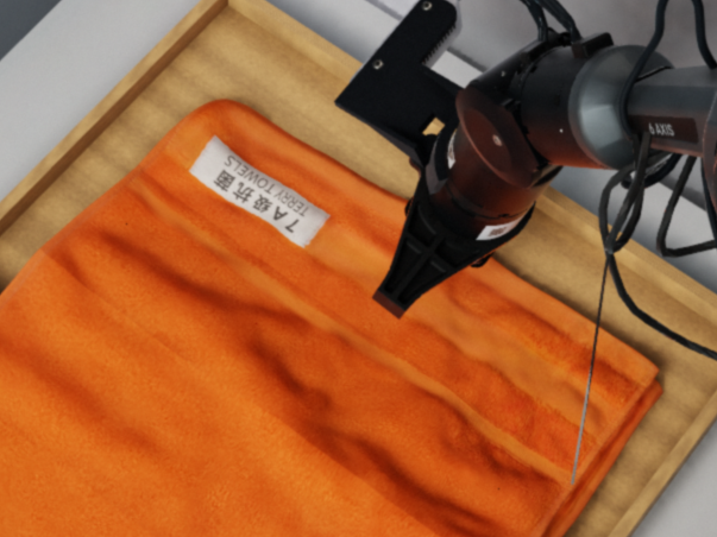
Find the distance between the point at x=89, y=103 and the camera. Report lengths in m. 1.277
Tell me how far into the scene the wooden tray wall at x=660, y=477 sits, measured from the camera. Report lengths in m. 1.148
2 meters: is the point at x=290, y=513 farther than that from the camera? No.
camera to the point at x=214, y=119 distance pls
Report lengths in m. 1.244
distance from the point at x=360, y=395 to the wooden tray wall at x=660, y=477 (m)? 0.174
